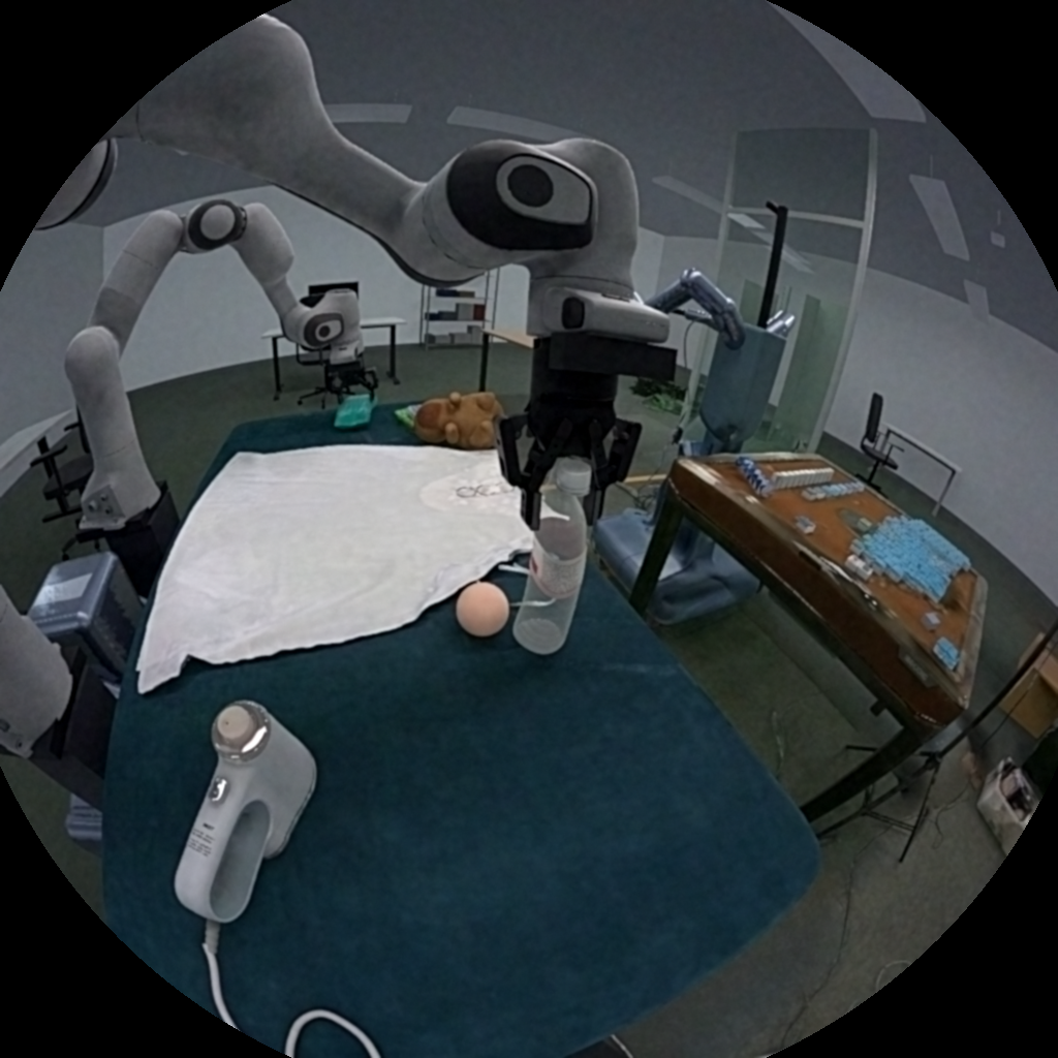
width across the light pink ball:
5.9 cm.
farther from lens, the white handheld steamer at pixel (x=226, y=854) or the light pink ball:
The light pink ball.
the clear water bottle at pixel (x=558, y=595) depth (from camera):
38.3 cm.
range the white cloth at pixel (x=292, y=548) to the mahjong tiles at pixel (x=885, y=552):
130.5 cm.
the white cloth at pixel (x=292, y=548) distance to camera:
55.3 cm.
depth to the brown plush animal:
87.6 cm.
